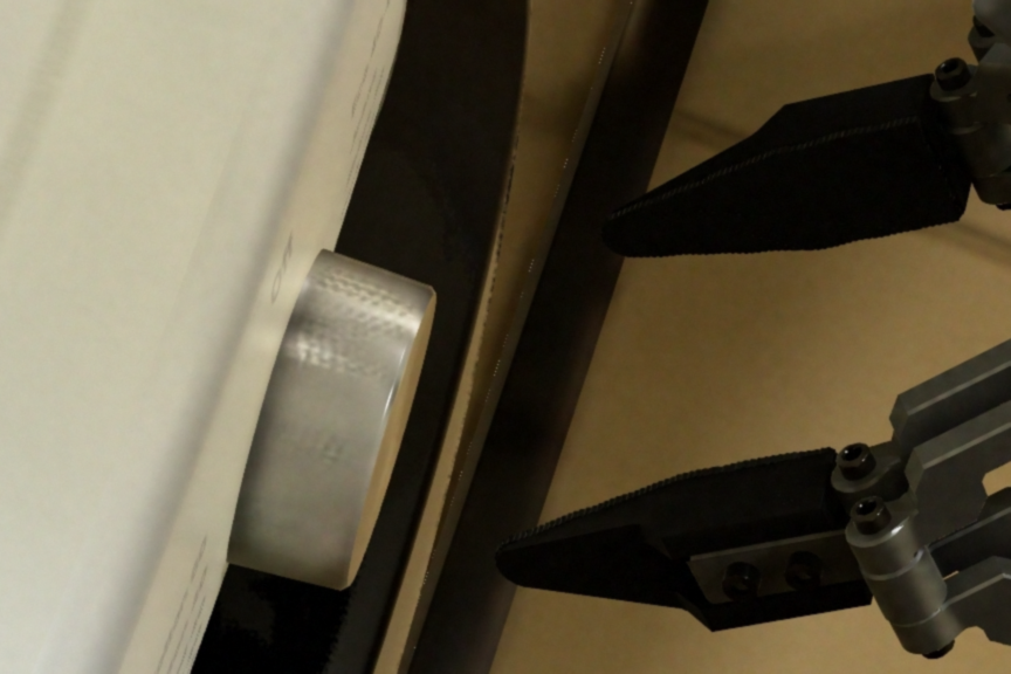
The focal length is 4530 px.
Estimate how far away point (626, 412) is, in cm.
157.4
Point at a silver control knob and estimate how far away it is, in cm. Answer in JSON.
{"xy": [339, 341], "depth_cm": 72.2}
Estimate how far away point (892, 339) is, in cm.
160.8
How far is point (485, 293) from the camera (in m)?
0.881
